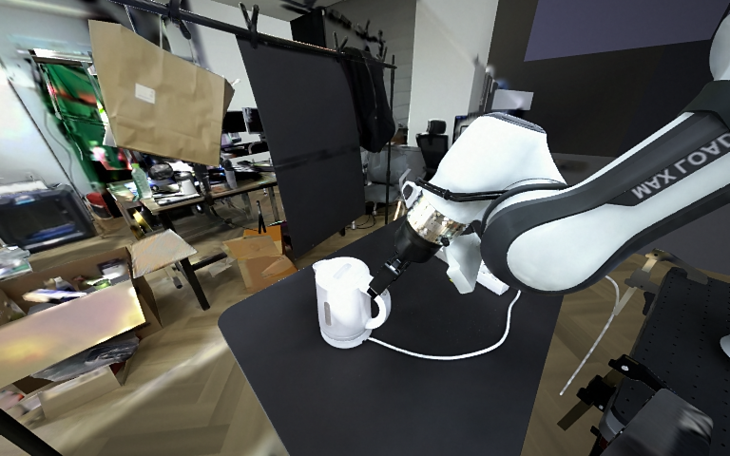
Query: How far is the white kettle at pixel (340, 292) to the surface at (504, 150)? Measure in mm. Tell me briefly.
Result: Roughly 371 millimetres in a straight line.
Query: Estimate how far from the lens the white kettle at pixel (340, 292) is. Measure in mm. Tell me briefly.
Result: Roughly 473 millimetres from the viewpoint.
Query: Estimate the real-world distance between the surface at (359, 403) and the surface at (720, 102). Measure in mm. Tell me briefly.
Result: Best guess: 565 millimetres.
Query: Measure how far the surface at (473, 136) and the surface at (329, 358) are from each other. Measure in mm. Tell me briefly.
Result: I get 525 millimetres.
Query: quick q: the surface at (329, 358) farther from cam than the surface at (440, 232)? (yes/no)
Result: Yes.
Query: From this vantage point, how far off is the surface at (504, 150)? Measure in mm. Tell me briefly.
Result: 250 millimetres from the camera.
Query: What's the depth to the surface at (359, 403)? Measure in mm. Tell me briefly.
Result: Roughly 445 millimetres from the viewpoint.
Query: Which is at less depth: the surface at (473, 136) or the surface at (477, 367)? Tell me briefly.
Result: The surface at (473, 136) sits closer.
